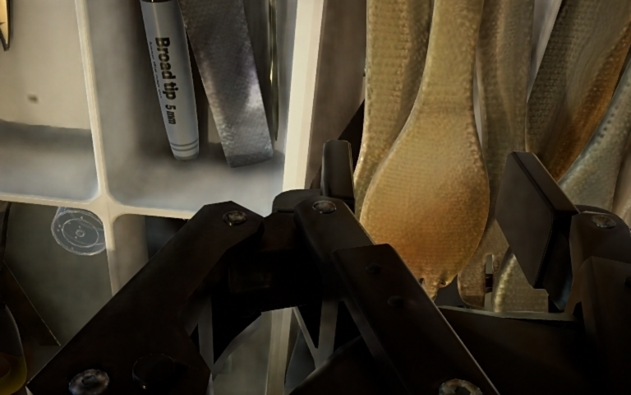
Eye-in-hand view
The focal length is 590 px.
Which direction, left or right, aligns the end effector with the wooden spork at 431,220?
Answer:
Right
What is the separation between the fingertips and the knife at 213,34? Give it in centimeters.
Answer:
About 14.4cm
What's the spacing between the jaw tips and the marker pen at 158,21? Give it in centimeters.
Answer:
About 15.9cm
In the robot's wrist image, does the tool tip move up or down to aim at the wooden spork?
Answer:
Down
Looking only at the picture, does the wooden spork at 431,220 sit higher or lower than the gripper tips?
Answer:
Lower
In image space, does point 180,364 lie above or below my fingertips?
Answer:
Below
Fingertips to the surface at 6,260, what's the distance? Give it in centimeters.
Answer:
About 31.2cm
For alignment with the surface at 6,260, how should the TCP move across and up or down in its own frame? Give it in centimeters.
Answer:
Left: 23.1cm and down: 13.9cm
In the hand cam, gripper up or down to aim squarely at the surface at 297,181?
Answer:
Down
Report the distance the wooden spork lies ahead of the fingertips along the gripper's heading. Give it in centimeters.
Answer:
About 7.5cm
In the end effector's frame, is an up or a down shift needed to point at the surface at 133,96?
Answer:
Down
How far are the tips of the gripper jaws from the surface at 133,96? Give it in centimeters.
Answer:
About 18.5cm
